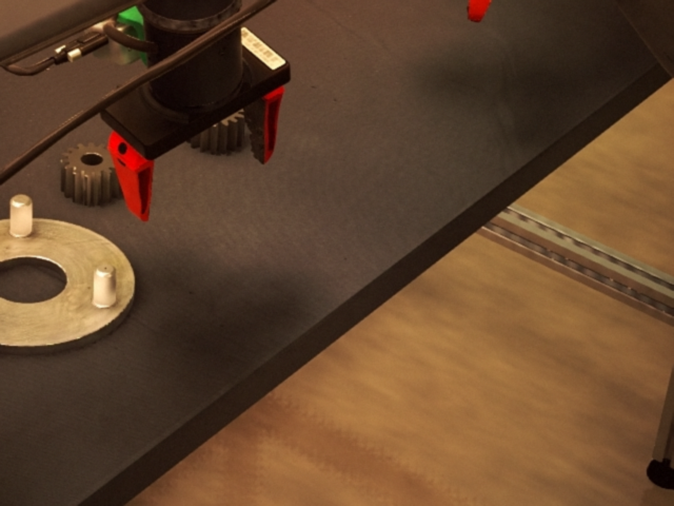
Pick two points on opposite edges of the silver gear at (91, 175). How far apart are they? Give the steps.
True size ≈ 4.4 cm
Edges: (91, 142), (91, 202)
Apparent size = 202 - 142 = 60 px
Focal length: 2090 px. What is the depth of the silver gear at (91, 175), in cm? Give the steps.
Depth = focal length * true size / apparent size = 2090 * 4.4 / 60 = 153.3 cm
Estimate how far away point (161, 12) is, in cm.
117.6
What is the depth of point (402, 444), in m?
2.63
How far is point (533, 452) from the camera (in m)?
2.64
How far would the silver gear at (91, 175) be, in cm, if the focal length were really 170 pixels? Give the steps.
Depth = focal length * true size / apparent size = 170 * 4.4 / 60 = 12.5 cm
